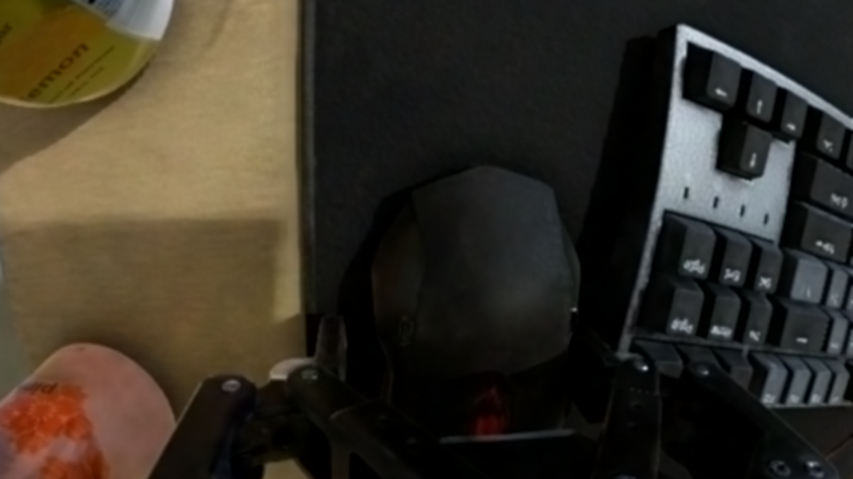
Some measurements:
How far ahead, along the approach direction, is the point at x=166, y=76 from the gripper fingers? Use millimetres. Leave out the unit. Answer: 5
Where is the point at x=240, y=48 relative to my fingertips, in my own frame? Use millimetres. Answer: 70 left, 97 up, 5 forward
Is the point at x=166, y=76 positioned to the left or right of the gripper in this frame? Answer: left
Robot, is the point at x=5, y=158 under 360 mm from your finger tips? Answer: yes
